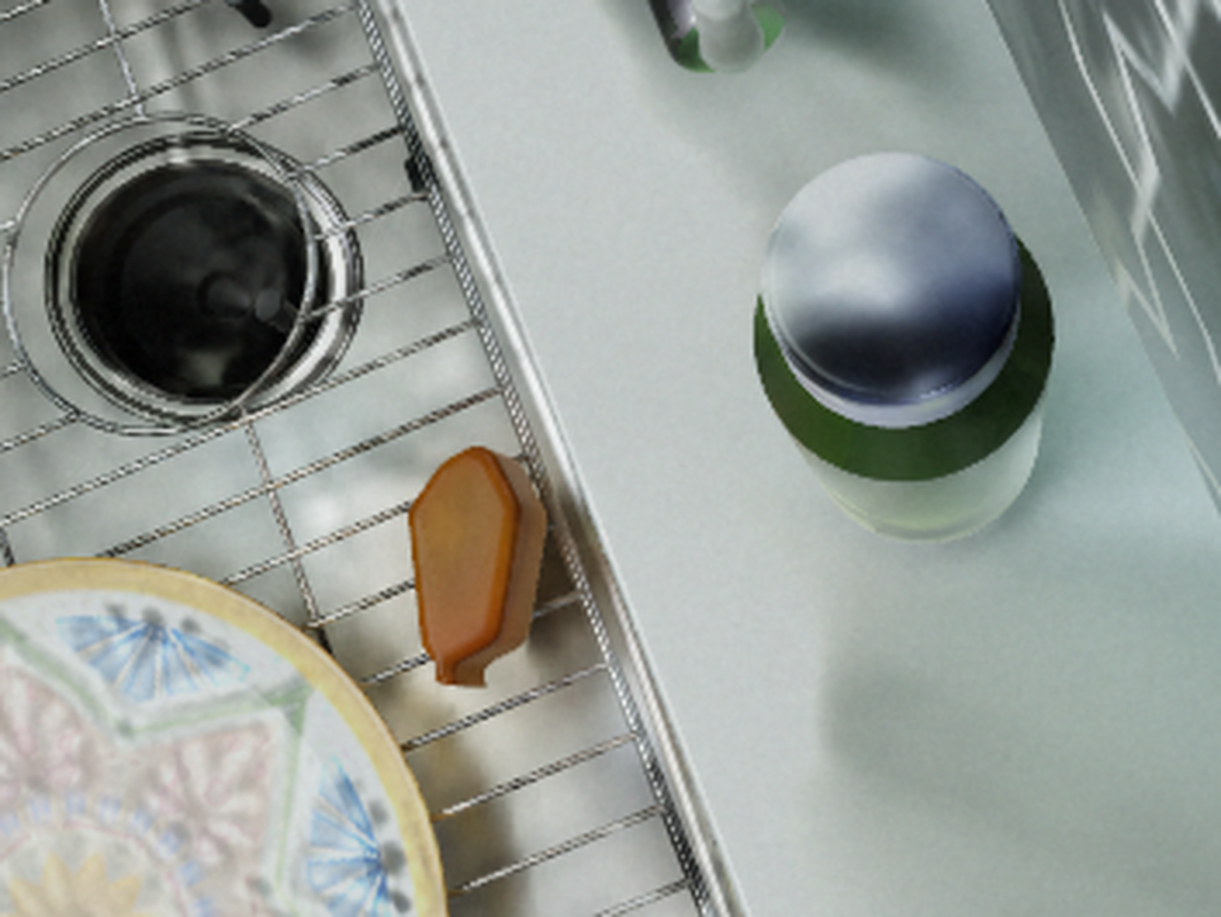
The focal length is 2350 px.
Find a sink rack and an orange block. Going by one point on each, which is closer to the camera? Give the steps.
Sink rack: pixel (254, 12), depth ≈ 89.3 cm
Orange block: pixel (465, 545), depth ≈ 77.5 cm
Compare the depths: 77.5 < 89.3
Closer to the camera: orange block
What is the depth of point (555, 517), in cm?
82.0
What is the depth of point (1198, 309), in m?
0.477
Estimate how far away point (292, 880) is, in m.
0.800
